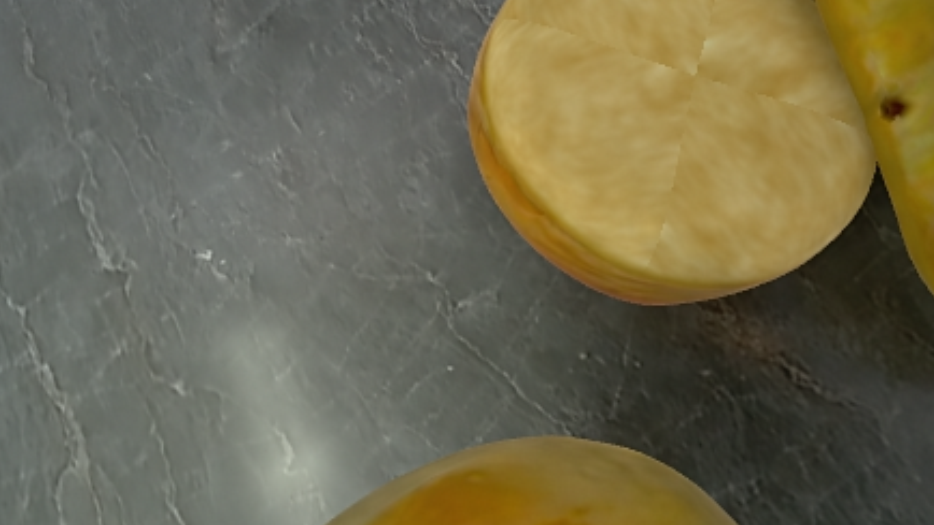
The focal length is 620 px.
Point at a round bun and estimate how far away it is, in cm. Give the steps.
Pixel: (724, 110)
Edge pixels: (488, 188), (830, 42)
Apparent size = √((830 - 488)² + (188 - 42)²) = 372 px
Physical size ≈ 8.7 cm
Distance from the camera = focal length · physical size / apparent size = 620 · 8.7 / 372 = 14.5 cm
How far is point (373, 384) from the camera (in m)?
0.19
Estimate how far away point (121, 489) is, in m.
0.20
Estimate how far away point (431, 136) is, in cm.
19.8
